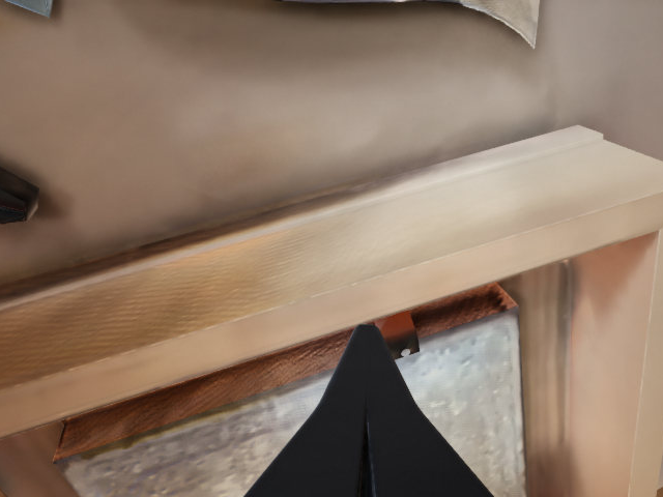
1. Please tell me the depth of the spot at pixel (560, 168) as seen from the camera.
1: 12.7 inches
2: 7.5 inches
2
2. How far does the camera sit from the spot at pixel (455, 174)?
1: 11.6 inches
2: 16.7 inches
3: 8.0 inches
3
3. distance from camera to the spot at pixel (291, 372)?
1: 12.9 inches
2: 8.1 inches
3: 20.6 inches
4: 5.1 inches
2
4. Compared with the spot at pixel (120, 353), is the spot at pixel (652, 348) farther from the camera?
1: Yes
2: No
1
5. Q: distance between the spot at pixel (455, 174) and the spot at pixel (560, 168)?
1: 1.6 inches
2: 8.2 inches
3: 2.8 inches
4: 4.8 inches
1
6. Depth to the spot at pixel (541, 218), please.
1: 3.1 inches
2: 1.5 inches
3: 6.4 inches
3
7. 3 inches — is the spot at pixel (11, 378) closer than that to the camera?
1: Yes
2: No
2
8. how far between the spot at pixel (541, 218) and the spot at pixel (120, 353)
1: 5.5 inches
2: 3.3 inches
1
